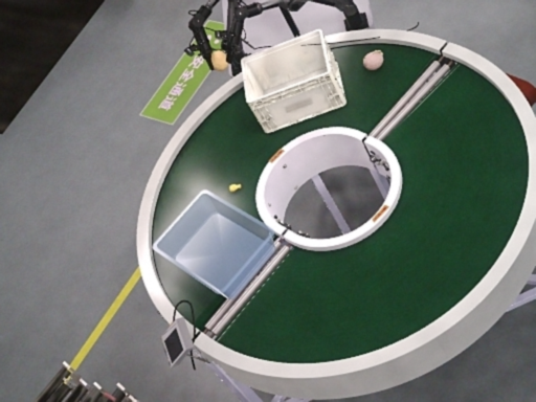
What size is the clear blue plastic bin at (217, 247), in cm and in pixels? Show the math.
True size ~ 35.3 cm
Endpoints: (194, 277), (240, 209)
Apparent size = sqrt((240 - 194)**2 + (277 - 209)**2) = 82 px
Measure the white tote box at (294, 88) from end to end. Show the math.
True size ~ 36.7 cm
Endpoints: (278, 43), (305, 119)
Apparent size = sqrt((305 - 278)**2 + (119 - 43)**2) = 81 px
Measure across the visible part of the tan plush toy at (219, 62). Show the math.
True size ~ 10.2 cm
Endpoints: (216, 49), (221, 70)
Apparent size = sqrt((221 - 216)**2 + (70 - 49)**2) = 22 px
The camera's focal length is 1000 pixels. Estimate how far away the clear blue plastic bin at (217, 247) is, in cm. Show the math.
Distance from the camera = focal length * true size / apparent size = 1000 * 35.3 / 82 = 430.5 cm
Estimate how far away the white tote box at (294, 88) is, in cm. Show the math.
Distance from the camera = focal length * true size / apparent size = 1000 * 36.7 / 81 = 453.1 cm
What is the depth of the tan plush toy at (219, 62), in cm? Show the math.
Distance from the camera = focal length * true size / apparent size = 1000 * 10.2 / 22 = 463.6 cm
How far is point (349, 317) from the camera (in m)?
3.859
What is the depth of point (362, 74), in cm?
458.6
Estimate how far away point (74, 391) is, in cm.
426.7
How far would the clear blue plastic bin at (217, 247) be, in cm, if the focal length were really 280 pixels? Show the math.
Distance from the camera = focal length * true size / apparent size = 280 * 35.3 / 82 = 120.5 cm
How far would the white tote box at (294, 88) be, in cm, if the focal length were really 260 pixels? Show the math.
Distance from the camera = focal length * true size / apparent size = 260 * 36.7 / 81 = 117.8 cm
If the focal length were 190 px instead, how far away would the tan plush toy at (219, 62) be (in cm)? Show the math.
Distance from the camera = focal length * true size / apparent size = 190 * 10.2 / 22 = 88.1 cm
